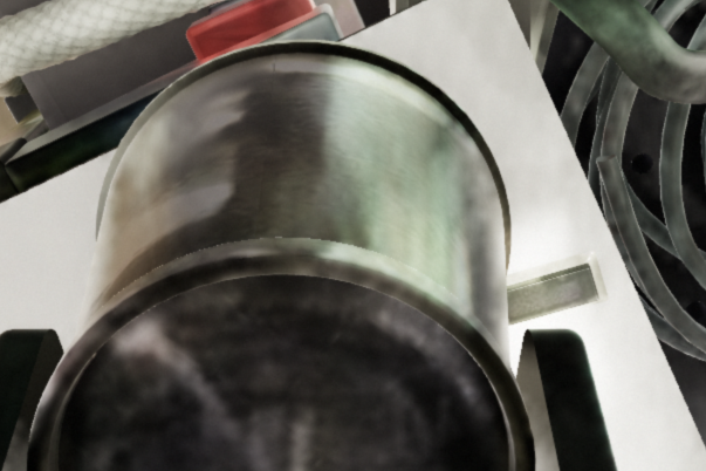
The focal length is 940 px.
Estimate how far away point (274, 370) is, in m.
0.099
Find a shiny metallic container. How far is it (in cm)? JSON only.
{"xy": [307, 244], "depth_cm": 9.6}
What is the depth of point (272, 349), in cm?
9.8
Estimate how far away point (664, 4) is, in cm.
23.1
